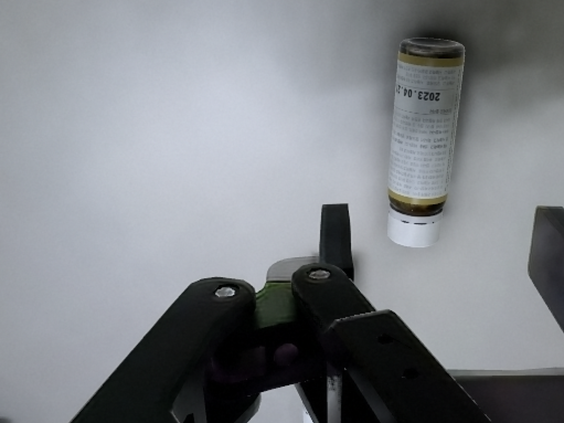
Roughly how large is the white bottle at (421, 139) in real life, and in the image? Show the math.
Physical size ~ 7.0 cm
Endpoints: (412, 224), (433, 38)
Size in the image = sqrt((433 - 412)**2 + (224 - 38)**2) = 187 px
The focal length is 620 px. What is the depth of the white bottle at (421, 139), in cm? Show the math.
Distance from the camera = focal length * physical size / size in the image = 620 * 7.0 / 187 = 23.2 cm
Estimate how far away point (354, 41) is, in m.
0.234
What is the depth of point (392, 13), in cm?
23.1
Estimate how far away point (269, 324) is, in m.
0.119
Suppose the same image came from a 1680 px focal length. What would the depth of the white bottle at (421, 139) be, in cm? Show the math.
Distance from the camera = focal length * physical size / size in the image = 1680 * 7.0 / 187 = 62.9 cm
